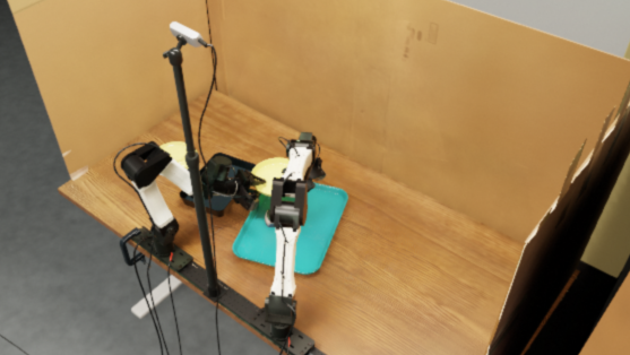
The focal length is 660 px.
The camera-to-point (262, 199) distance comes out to 232cm.
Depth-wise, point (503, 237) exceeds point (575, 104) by 40cm.
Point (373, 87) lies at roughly 222cm from the camera.
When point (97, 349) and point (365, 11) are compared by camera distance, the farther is point (97, 349).
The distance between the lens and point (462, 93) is 201cm.
